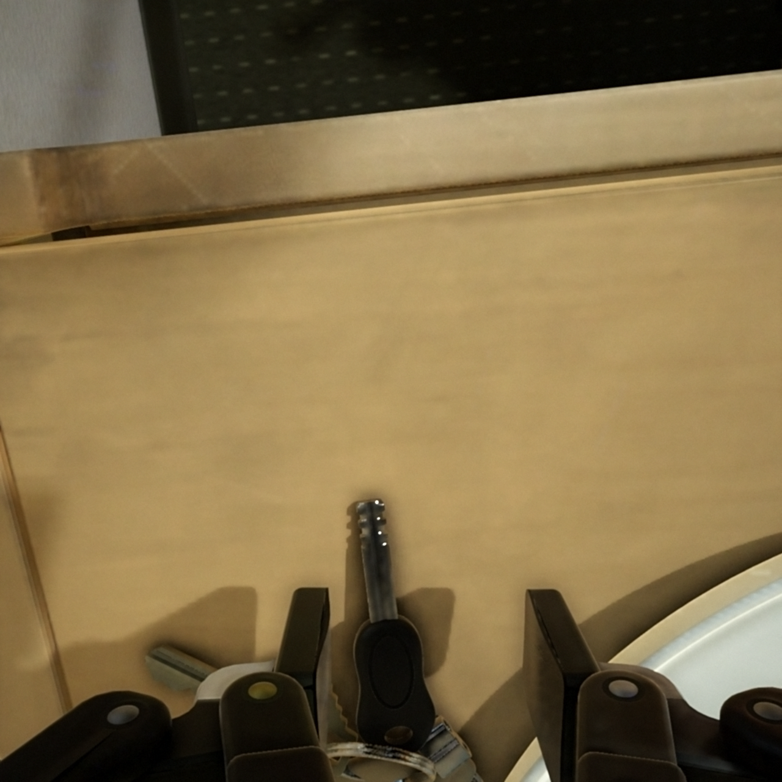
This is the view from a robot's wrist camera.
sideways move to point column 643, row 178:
Right: 53mm.
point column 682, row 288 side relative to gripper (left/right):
Right.
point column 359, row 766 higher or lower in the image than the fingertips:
Lower.
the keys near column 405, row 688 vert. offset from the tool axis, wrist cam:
Down: 21mm.
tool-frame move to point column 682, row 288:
Right: 52mm, up: 67mm and forward: 14mm.
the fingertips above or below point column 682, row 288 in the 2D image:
Below.
